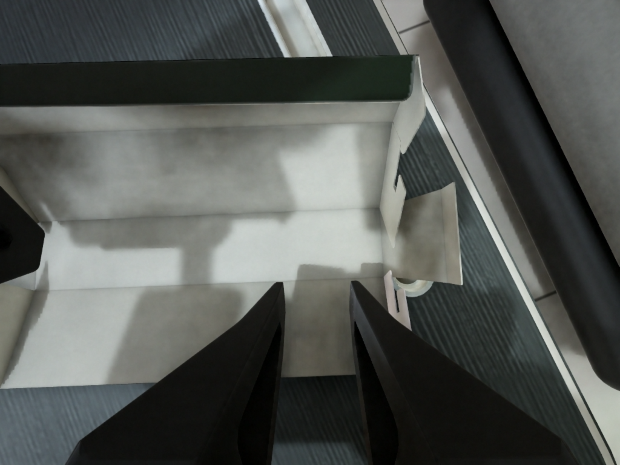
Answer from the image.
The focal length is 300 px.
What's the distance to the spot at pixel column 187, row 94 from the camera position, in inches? The camera is 3.3 inches from the spot at pixel column 187, row 94.
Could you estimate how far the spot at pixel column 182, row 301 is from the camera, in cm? Looks like 13.6 centimetres.
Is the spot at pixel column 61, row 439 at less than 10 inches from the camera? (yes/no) Yes
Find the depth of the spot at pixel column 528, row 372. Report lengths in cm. It's about 13.7 centimetres away.
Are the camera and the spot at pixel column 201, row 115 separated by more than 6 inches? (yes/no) No
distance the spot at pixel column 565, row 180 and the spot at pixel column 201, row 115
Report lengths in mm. About 325 millimetres apart.
